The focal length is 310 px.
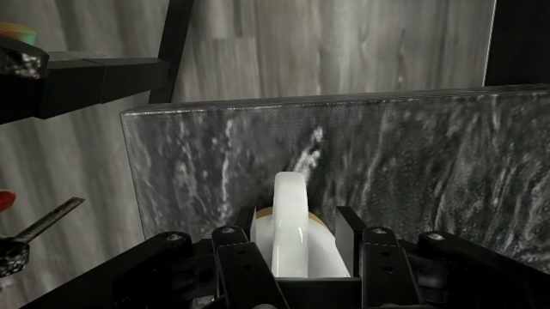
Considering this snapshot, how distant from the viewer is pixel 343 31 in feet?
3.669

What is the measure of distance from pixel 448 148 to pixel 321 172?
0.312 feet

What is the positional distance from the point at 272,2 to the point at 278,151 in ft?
3.307

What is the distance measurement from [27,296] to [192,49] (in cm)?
137.8

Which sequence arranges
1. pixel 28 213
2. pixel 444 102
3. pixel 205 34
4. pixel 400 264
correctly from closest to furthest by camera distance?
pixel 400 264
pixel 444 102
pixel 205 34
pixel 28 213

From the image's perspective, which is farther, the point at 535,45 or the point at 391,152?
the point at 535,45

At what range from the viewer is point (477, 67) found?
3.804 ft

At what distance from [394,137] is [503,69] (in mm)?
1244

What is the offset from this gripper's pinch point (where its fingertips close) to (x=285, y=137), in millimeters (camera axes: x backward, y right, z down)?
(-65, -3, -49)

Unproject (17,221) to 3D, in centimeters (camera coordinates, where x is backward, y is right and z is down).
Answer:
(-133.0, -109.9, 28.8)

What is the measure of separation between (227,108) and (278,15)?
993 millimetres

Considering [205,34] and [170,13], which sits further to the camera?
[205,34]

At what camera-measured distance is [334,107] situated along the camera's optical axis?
8.74 inches

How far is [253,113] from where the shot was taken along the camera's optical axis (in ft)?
0.731

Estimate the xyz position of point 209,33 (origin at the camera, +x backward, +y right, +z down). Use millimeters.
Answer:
(-1117, -236, -433)

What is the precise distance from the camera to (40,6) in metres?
1.085

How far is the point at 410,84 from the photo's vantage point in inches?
46.29

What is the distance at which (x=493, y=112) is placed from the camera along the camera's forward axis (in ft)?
0.736

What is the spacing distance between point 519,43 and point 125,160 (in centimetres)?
155.7

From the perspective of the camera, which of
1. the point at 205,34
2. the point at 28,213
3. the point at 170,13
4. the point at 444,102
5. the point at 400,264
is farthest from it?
the point at 28,213

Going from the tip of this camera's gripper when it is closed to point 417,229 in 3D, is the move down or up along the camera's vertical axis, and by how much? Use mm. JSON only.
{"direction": "down", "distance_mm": 24}

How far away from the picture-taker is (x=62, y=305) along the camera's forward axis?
0.070m

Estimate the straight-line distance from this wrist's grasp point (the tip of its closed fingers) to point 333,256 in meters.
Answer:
0.039

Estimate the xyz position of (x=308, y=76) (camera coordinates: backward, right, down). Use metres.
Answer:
(-1.164, 0.124, -0.291)

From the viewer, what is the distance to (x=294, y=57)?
1143 millimetres

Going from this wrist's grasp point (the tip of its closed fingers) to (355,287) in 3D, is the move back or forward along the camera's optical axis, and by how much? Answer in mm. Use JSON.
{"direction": "back", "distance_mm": 82}

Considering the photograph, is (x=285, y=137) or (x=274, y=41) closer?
(x=285, y=137)
